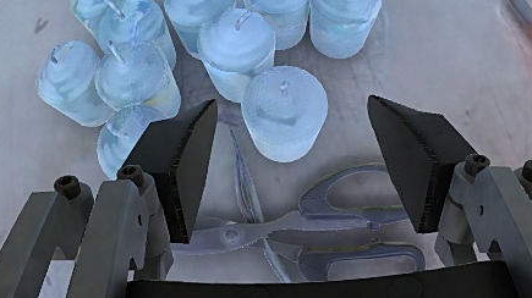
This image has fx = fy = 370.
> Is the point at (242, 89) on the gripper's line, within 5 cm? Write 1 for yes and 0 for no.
1
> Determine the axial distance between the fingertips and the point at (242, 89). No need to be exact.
~5 cm.
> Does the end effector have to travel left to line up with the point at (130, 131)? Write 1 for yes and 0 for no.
1
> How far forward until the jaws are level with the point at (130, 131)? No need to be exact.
~1 cm.
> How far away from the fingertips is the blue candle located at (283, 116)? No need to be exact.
~2 cm.
